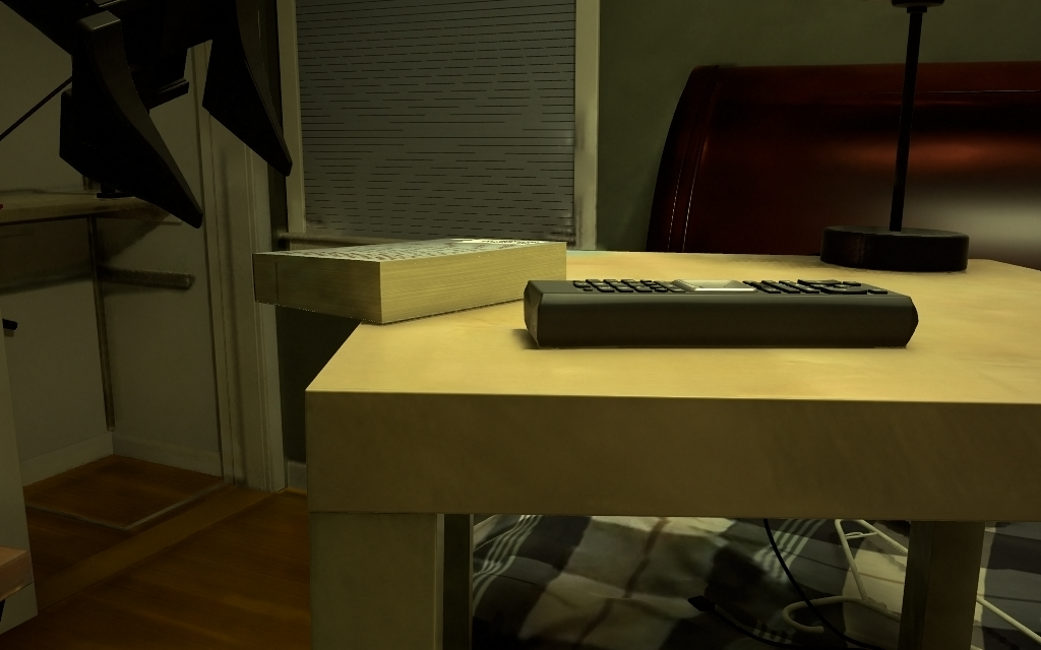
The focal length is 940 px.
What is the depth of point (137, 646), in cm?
218.2
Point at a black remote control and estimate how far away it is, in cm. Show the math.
Location: (591, 324)
Edge pixels: (523, 313), (916, 312)
Span in the image = √((916 − 523)² + (313 − 312)²) = 393 px
Physical span ≈ 19.2 cm
Distance from the camera = focal length × physical span / span in the image = 940 × 19.2 / 393 = 45.9 cm
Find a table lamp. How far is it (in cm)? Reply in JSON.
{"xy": [912, 254], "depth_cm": 77.3}
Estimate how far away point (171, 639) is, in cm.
221.3
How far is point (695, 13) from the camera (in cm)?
228.5
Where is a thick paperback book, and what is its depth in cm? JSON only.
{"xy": [305, 285], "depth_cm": 52.1}
